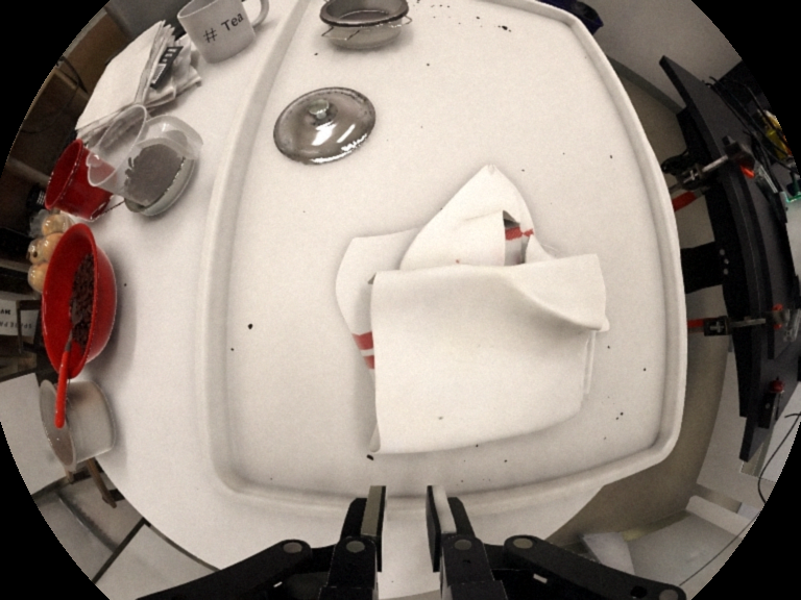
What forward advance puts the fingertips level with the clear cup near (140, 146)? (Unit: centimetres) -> 1.1 centimetres or so.
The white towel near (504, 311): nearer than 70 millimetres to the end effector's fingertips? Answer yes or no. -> no
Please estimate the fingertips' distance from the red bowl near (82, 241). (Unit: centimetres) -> My estimate: 39.4 centimetres.
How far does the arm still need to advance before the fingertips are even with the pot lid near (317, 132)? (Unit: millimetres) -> Around 78 millimetres forward.
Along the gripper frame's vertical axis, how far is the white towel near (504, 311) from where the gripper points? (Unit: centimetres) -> Move 8.7 centimetres up.
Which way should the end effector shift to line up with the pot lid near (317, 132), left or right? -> Left, judging by the image.
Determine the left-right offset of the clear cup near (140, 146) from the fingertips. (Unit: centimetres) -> Around 21.1 centimetres left.
